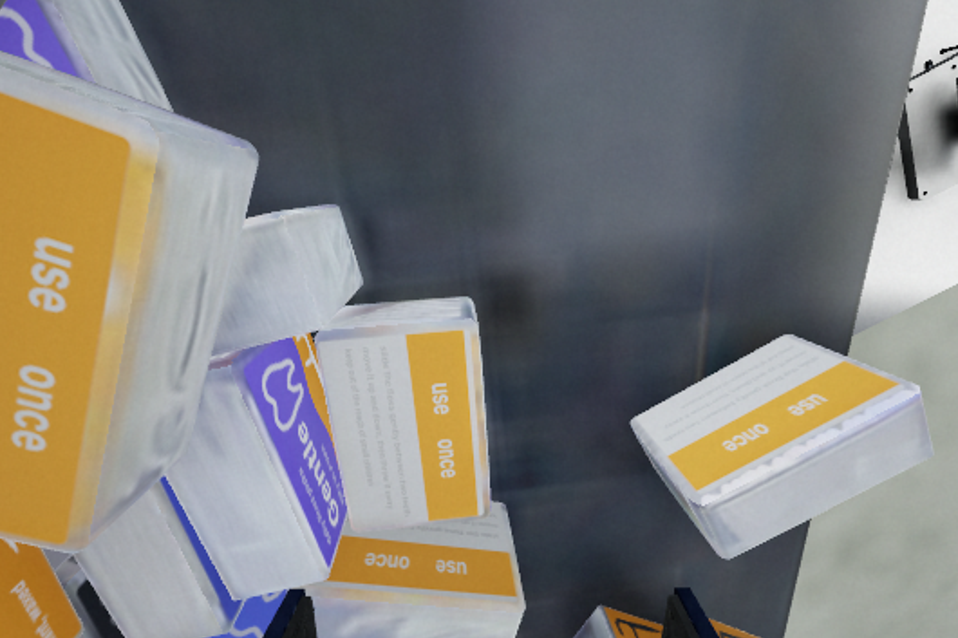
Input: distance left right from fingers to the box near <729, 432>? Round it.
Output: My estimate is 10 centimetres to the right.
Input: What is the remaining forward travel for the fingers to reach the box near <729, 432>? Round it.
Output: Around 6 centimetres to go.
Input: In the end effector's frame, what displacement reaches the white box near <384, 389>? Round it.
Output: Should be 4 centimetres to the left, 4 centimetres up and 5 centimetres forward.
